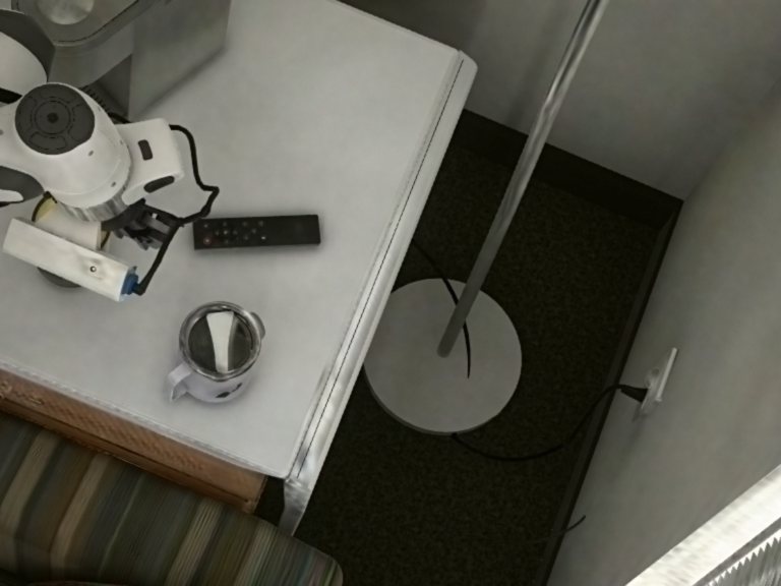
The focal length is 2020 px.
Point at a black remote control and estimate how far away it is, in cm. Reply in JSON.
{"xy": [283, 232], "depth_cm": 242.1}
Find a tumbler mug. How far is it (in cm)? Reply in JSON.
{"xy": [232, 388], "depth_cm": 230.3}
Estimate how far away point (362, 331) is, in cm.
242.9
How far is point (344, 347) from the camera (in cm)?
241.0
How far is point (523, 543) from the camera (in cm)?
296.4
